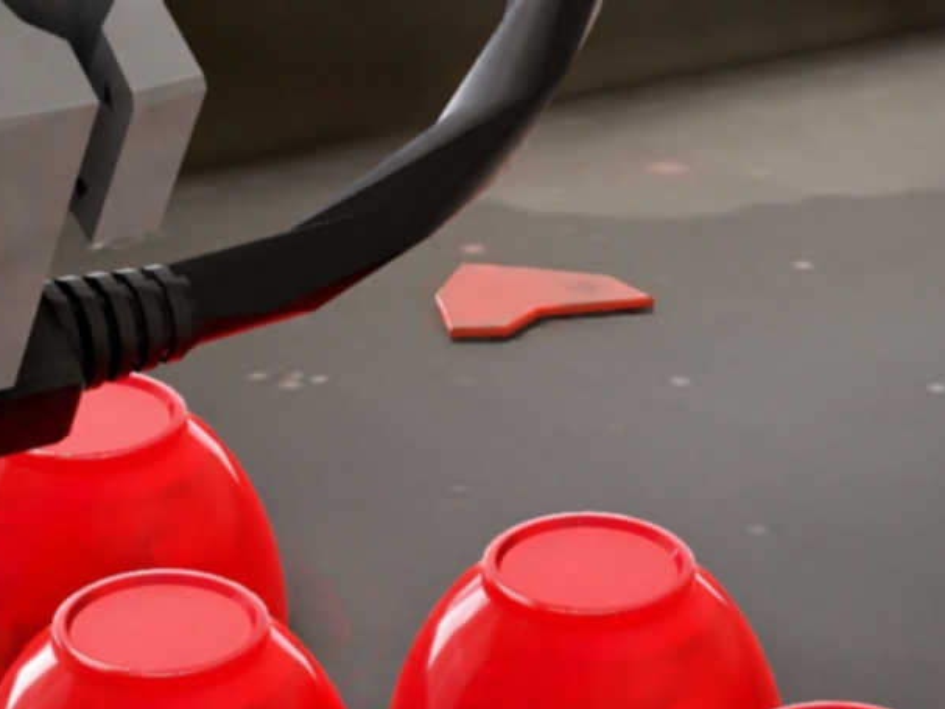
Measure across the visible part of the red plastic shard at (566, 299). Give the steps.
Real size ≈ 2.7 cm
Edge pixels: (436, 299), (653, 299)
Size in pixels = 653 - 436 = 217 px
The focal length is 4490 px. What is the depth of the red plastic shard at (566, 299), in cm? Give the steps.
Distance = focal length · real size / size in pixels = 4490 · 2.7 / 217 = 55.9 cm
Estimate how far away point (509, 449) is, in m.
0.519
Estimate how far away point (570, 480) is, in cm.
51.2
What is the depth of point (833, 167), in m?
0.589
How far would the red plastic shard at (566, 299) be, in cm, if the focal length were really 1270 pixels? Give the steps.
Distance = focal length · real size / size in pixels = 1270 · 2.7 / 217 = 15.8 cm
